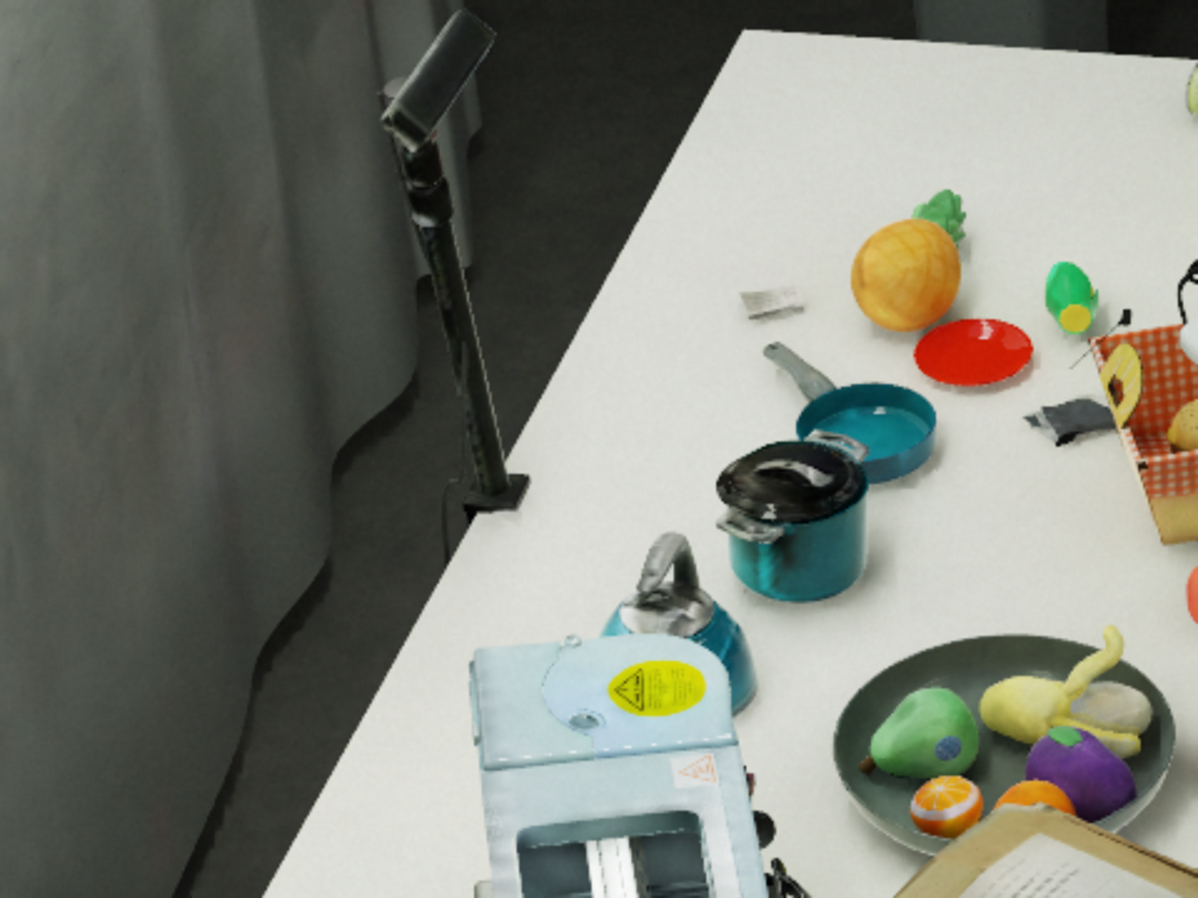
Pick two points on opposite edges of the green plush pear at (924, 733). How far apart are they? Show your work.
True span ≈ 7.2 cm
Opposite edges: (879, 730), (978, 737)
Span in pixels = √((978 - 879)² + (737 - 730)²) = 99 px
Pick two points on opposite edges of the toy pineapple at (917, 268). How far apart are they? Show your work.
True span ≈ 9.6 cm
Opposite edges: (859, 305), (956, 244)
Span in pixels = √((956 - 859)² + (305 - 244)²) = 115 px
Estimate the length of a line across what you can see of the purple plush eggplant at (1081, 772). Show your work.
True span ≈ 7.9 cm
Opposite edges: (1038, 740), (1124, 805)
Span in pixels = √((1124 - 1038)² + (805 - 740)²) = 108 px
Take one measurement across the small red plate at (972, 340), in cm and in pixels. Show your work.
True span ≈ 9.8 cm
Opposite edges: (913, 352), (1032, 352)
Span in pixels = 1032 - 913 = 119 px
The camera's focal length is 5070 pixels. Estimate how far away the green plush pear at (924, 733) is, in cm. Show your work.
Depth = focal length · true span / span in pixels = 5070 · 7.2 / 99 = 368.7 cm
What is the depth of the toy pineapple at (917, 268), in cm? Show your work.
Depth = focal length · true span / span in pixels = 5070 · 9.6 / 115 = 423.2 cm
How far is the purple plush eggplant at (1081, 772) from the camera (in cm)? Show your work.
Depth = focal length · true span / span in pixels = 5070 · 7.9 / 108 = 370.9 cm
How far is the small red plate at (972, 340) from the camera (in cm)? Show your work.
Depth = focal length · true span / span in pixels = 5070 · 9.8 / 119 = 417.5 cm
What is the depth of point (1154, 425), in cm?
403.6
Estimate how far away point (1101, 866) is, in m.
3.448
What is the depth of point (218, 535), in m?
4.985
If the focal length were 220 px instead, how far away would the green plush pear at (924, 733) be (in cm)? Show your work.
Depth = focal length · true span / span in pixels = 220 · 7.2 / 99 = 16.0 cm
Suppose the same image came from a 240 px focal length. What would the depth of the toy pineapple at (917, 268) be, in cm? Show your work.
Depth = focal length · true span / span in pixels = 240 · 9.6 / 115 = 20.0 cm
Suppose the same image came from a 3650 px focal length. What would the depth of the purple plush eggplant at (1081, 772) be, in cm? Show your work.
Depth = focal length · true span / span in pixels = 3650 · 7.9 / 108 = 267.0 cm
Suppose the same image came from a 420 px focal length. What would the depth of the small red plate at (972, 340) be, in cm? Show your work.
Depth = focal length · true span / span in pixels = 420 · 9.8 / 119 = 34.6 cm
